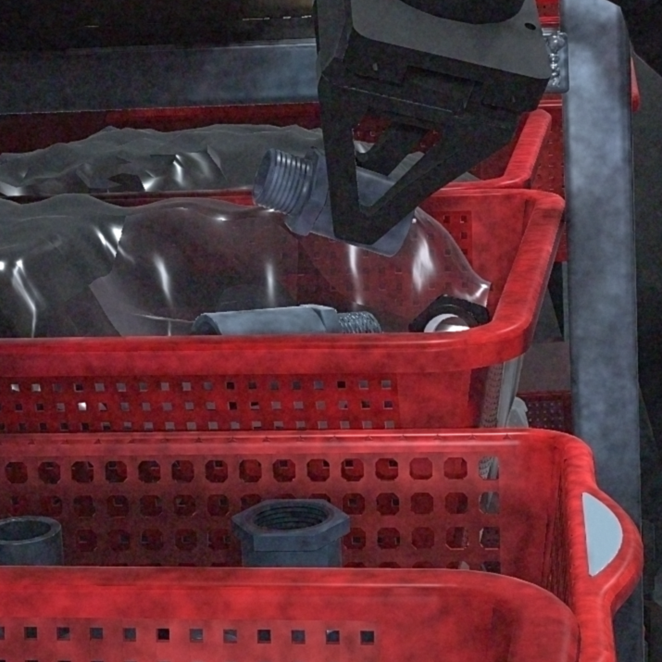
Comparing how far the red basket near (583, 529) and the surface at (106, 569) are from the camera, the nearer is the surface at (106, 569).
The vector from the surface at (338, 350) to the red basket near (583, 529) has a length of 124 millimetres.
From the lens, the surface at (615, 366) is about 851 millimetres away.
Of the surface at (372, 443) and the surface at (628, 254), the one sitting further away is the surface at (628, 254).
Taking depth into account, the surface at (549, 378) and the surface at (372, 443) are 1866 millimetres apart.
